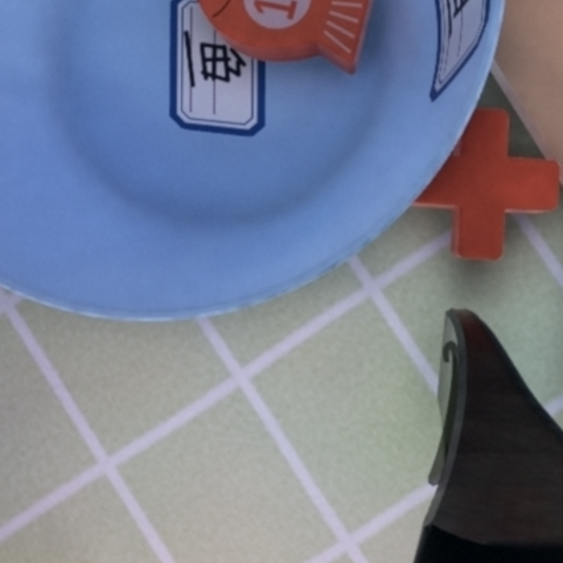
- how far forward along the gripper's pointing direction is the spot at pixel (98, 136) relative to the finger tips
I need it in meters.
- 0.046 metres
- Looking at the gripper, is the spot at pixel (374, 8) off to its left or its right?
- left
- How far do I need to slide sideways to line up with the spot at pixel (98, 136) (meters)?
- left: 0.093 metres
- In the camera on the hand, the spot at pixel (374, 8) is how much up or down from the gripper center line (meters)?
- up: 0.062 metres
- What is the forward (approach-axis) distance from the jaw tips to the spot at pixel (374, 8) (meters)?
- 0.052 metres
